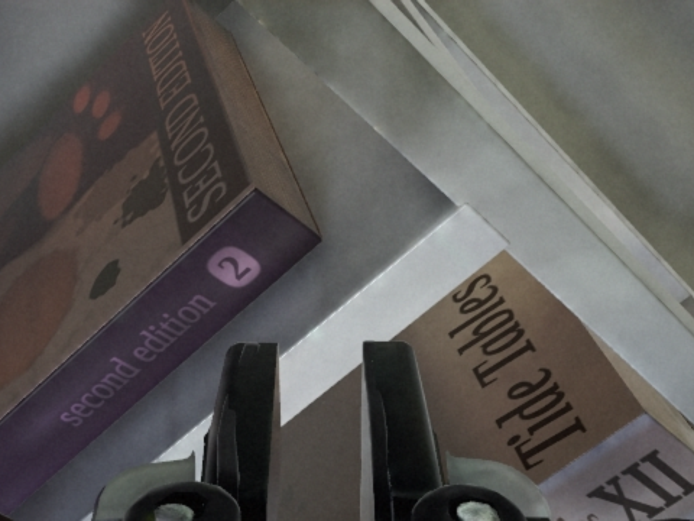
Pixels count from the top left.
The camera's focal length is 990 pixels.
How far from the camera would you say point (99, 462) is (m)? 0.243 meters.
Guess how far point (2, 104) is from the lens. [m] 0.389 meters.
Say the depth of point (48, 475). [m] 0.251 meters.
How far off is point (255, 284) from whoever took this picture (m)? 0.233 meters.
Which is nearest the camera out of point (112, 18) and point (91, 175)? Point (91, 175).
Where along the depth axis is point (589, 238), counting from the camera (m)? 0.219 meters.
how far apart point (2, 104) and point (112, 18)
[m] 0.059 meters.
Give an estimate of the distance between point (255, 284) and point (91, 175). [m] 0.079 meters.
